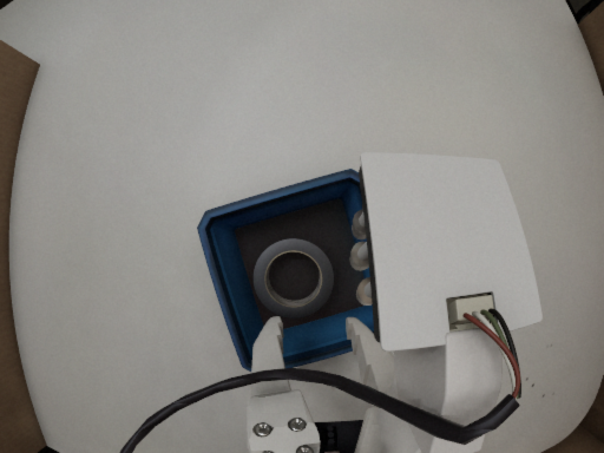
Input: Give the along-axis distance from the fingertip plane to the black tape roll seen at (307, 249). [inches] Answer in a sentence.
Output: The along-axis distance from the fingertips to the black tape roll seen at (307, 249) works out to 2.7 in.
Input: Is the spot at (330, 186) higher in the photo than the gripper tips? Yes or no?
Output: Yes.
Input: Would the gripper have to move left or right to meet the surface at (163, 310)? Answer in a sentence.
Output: The lateral correction needed for the surface at (163, 310) is to the left.
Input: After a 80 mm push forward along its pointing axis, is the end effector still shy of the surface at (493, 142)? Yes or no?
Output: yes
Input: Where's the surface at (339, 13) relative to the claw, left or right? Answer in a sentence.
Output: In this image, the surface at (339, 13) sits on the gripper's right.
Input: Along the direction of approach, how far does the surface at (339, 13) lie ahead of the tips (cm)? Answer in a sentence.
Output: The along-axis distance from the fingertips to the surface at (339, 13) works out to 18.4 cm.
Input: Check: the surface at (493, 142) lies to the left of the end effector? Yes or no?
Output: no
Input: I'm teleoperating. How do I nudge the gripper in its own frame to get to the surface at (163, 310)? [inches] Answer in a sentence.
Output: Using the gripper's own axes, the move from the fingertips to the surface at (163, 310) is 5.1 in to the left, 2.1 in down and 2.6 in forward.
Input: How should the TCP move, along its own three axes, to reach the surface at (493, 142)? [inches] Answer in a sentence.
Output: The fingertips will meet the surface at (493, 142) after a gripper-frame move of 7.0 in to the right, 3.4 in up and 5.1 in forward.
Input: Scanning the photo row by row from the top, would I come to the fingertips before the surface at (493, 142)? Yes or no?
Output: No.
